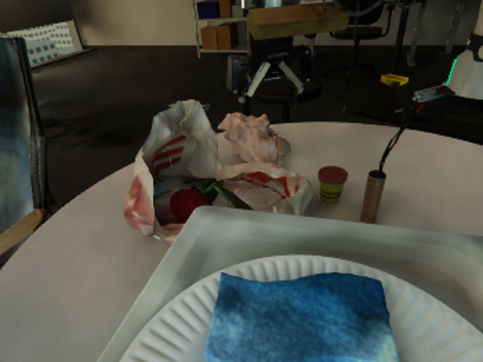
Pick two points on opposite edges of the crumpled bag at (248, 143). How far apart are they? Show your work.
Real size ≈ 9.7 cm
Endpoints: (236, 155), (269, 127)
Size in the image = sqrt((269 - 236)^2 + (155 - 127)^2) = 43 px
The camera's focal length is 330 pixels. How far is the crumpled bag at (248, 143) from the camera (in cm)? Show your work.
Distance from the camera = focal length * real size / size in the image = 330 * 9.7 / 43 = 74.4 cm
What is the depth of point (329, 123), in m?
0.87
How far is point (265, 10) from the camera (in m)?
0.44
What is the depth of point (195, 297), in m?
0.23
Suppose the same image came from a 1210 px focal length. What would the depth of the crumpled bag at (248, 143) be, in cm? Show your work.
Distance from the camera = focal length * real size / size in the image = 1210 * 9.7 / 43 = 273.0 cm
